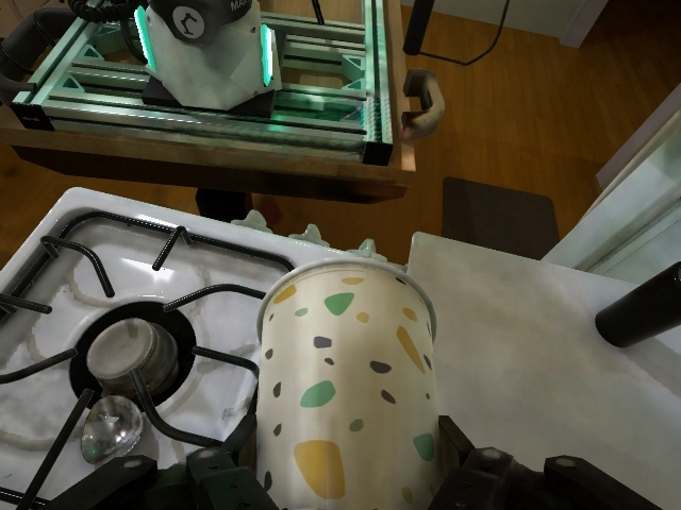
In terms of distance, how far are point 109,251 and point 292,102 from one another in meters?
0.328

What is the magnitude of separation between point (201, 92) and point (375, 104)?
244 millimetres

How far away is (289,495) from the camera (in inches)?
4.31

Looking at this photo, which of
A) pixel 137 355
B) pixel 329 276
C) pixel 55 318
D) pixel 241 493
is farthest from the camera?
pixel 55 318

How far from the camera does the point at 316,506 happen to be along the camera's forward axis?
0.343ft

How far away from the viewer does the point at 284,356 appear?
15.2cm

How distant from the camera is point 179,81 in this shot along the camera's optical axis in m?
0.499

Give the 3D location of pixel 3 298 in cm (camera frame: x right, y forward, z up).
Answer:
(-26.0, 30.2, -3.3)

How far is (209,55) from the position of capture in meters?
0.467

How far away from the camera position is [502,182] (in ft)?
6.010

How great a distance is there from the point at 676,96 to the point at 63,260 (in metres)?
2.034

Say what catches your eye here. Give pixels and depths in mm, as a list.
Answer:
- metal spoon (121, 441): 296 mm
- black cylinder (626, 328): 330 mm
- black stove grate (10, 300): 302 mm

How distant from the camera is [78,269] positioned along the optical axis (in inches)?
14.88

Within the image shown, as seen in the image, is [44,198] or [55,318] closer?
[55,318]

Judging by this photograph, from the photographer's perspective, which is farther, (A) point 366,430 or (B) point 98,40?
(B) point 98,40

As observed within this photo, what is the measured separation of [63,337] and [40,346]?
1.8 centimetres

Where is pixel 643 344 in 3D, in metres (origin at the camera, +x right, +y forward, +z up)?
(0.275, 0.355, -0.082)

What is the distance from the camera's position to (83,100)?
0.521 meters
